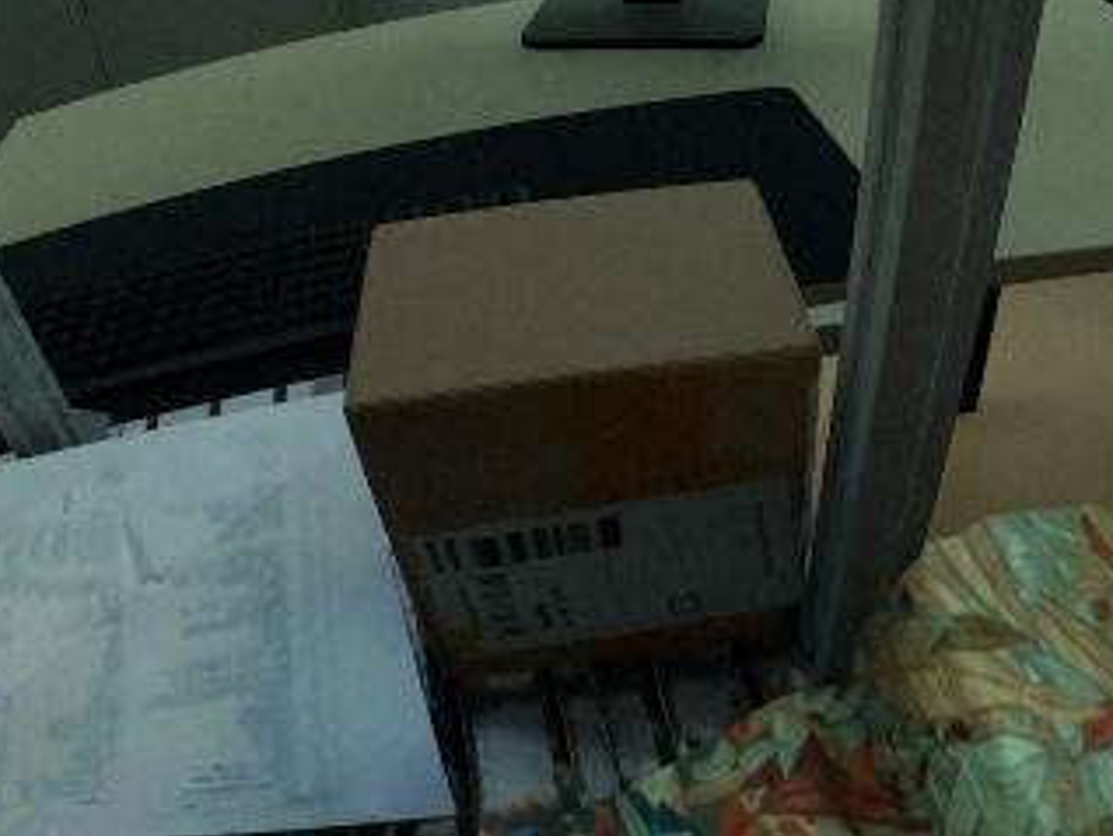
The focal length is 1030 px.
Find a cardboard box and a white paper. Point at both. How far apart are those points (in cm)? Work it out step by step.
Cardboard box: pixel (568, 473), depth ≈ 33.0 cm
White paper: pixel (145, 645), depth ≈ 36.0 cm
Gap in the image plane ≈ 18.8 cm
Depth gap = 36.0 - 33.0 = 3.0 cm
Straight-line distance = sqrt(gap in the image plane^2 + depth gap^2) = sqrt(18.8^2 + 3.0^2) = 19.0 cm
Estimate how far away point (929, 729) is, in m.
0.336
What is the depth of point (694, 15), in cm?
94.8
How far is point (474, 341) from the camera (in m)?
0.315
